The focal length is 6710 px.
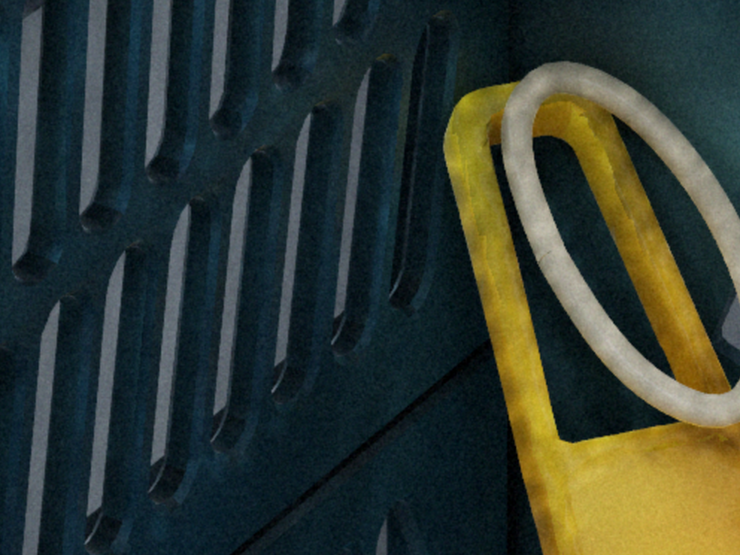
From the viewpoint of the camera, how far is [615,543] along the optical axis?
0.497m

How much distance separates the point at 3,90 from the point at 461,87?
66mm

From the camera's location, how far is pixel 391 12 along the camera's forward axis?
50.0 cm

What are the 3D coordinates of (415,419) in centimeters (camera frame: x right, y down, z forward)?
(0.4, 1.1, 52.1)

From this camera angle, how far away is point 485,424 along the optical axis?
53.1 centimetres

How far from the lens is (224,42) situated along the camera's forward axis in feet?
1.785

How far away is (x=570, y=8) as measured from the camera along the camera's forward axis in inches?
20.28

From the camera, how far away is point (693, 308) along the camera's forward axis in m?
0.508

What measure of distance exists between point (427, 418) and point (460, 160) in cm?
2.4

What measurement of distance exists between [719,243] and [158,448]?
7.1 cm

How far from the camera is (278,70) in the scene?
0.492 m

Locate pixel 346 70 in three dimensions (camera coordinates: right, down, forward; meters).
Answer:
(-0.002, -0.015, 0.497)

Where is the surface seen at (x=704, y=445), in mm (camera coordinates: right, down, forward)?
(25, 13, 503)

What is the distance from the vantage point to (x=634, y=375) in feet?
1.634

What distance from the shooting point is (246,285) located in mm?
495
